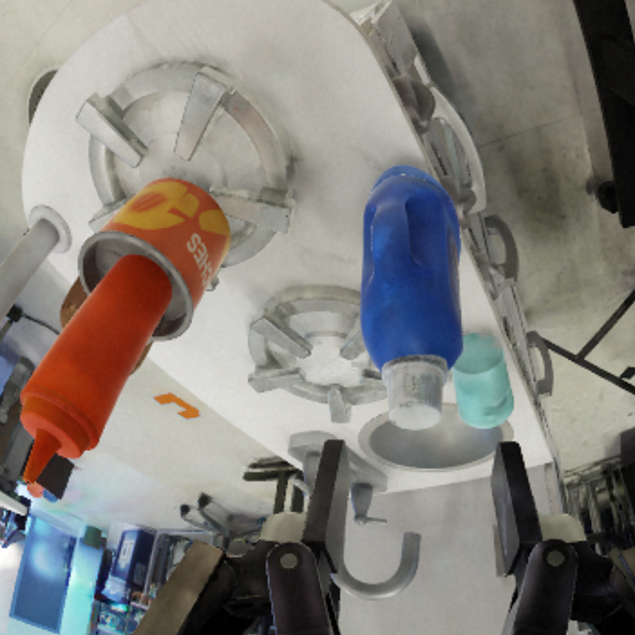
Tell me the distance from the camera to the red sauce bottle at pixel [114, 333].
[a] 1.5 in
[b] 3.0 in
[c] 6.1 in
-> [c]
Tell me the distance from the camera to the mint green cup at pixel [474, 369].
[a] 6.9 in
[b] 24.2 in
[c] 10.5 in
[d] 15.9 in
-> [c]
Which object, the tap spout at pixel [348, 585] or the blue detergent bottle at pixel [417, 243], has more distance to the camera?
[a] the blue detergent bottle
[b] the tap spout
-> [b]
How much distance lies between the red sauce bottle at pixel [114, 333] and the blue detergent bottle at pixel [417, 243], point to point?
[a] 22.5 in
[b] 5.1 in
[c] 13.7 in
[d] 8.4 in
-> [b]
What is the true 3D distance from the tap spout at pixel [348, 585] to the mint green cup at pixel [474, 369]?
[a] 10.8 in
[b] 30.3 in
[c] 50.7 in
[d] 18.1 in
-> [a]
